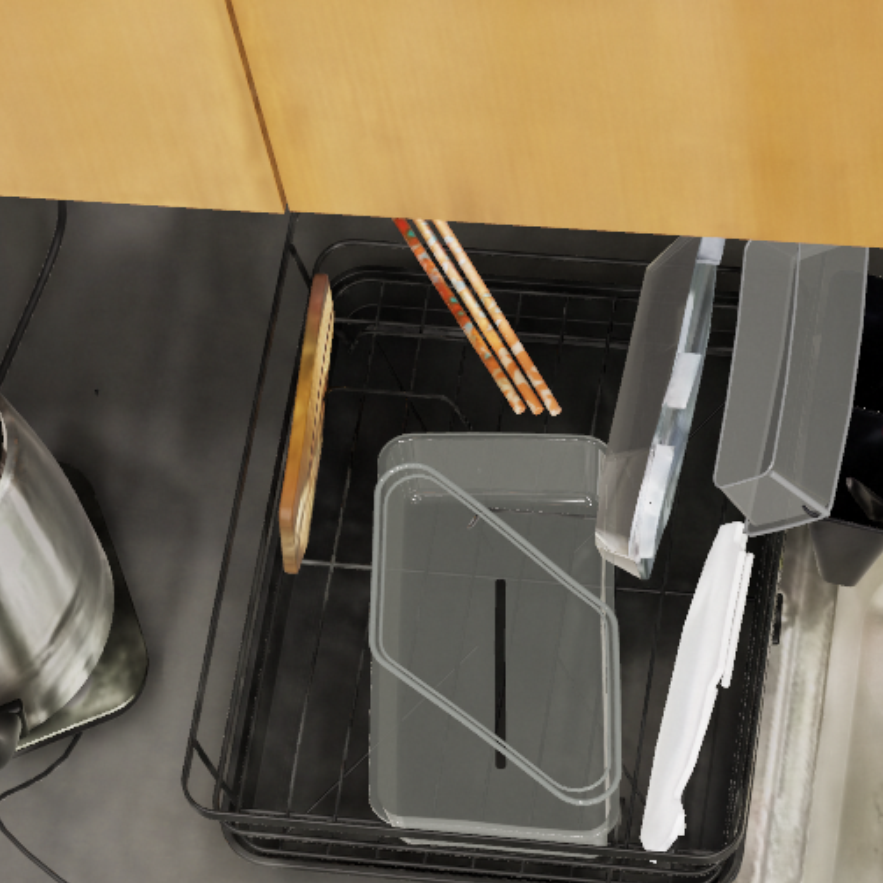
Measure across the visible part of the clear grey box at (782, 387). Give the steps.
True span ~ 6.8 cm
Endpoints: (728, 380), (853, 397)
Span in pixels = sqrt((853 - 728)**2 + (397 - 380)**2) = 126 px
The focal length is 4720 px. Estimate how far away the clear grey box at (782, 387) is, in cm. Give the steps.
Depth = focal length * true span / span in pixels = 4720 * 6.8 / 126 = 254.7 cm
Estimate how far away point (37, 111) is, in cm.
220.6
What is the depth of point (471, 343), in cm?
264.4
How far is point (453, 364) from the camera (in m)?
2.767
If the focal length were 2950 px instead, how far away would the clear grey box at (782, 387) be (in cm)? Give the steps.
Depth = focal length * true span / span in pixels = 2950 * 6.8 / 126 = 159.2 cm
